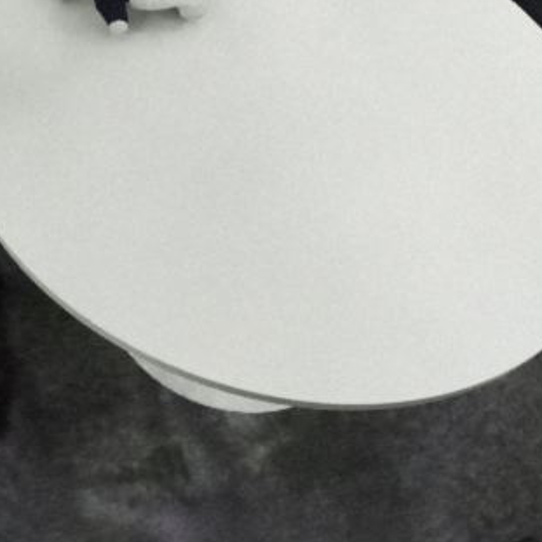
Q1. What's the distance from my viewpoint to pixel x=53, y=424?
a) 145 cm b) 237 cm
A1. a) 145 cm

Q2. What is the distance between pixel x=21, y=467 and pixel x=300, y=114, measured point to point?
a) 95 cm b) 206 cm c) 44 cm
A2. a) 95 cm

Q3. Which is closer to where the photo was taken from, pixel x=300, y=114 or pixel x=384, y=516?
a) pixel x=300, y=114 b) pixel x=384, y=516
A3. a) pixel x=300, y=114

